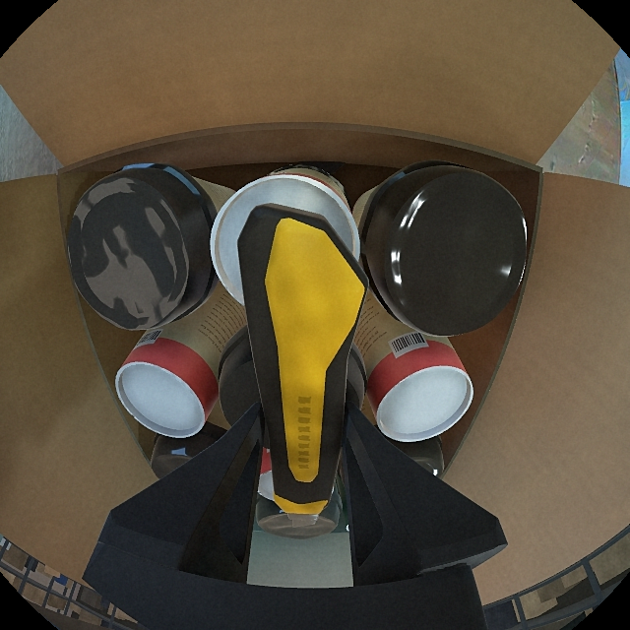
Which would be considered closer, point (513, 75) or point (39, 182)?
point (513, 75)

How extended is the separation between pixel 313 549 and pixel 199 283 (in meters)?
0.28

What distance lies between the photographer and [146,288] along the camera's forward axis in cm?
10.7

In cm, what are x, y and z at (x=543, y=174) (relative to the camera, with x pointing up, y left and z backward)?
(6.8, -11.1, -9.1)

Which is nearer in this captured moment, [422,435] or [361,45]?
[361,45]

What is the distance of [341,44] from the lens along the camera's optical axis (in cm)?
5.8

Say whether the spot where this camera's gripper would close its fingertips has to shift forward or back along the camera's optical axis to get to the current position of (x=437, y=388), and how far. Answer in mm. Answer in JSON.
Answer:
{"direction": "forward", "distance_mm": 27}

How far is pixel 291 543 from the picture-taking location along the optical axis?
22.6cm

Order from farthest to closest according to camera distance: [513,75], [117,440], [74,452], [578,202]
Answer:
[117,440], [74,452], [578,202], [513,75]

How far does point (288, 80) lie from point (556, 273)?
13.9 centimetres

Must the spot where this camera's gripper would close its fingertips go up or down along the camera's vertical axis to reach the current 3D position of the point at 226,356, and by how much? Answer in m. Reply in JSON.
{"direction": "up", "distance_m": 0.018}

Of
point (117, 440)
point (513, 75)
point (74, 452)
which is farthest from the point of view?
point (117, 440)

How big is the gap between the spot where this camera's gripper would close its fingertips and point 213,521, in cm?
6.6

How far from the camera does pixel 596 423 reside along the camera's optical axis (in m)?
0.07

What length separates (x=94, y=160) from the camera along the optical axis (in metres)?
0.09

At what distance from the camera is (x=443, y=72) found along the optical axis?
0.06 m

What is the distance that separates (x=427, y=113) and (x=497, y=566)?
266mm

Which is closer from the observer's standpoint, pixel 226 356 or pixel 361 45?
pixel 361 45

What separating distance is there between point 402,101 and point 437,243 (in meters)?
0.06

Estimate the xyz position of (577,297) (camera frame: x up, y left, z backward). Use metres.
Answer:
(0.008, -0.117, -0.086)

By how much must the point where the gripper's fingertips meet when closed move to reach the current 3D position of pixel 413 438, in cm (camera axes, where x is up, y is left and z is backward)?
(-3.3, -6.3, -3.8)

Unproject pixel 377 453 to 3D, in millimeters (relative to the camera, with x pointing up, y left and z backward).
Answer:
(-36, -16, -66)

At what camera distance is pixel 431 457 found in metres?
0.16

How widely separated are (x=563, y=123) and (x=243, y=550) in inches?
8.11

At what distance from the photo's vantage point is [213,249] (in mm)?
99

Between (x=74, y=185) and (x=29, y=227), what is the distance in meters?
0.04

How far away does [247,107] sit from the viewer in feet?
0.27
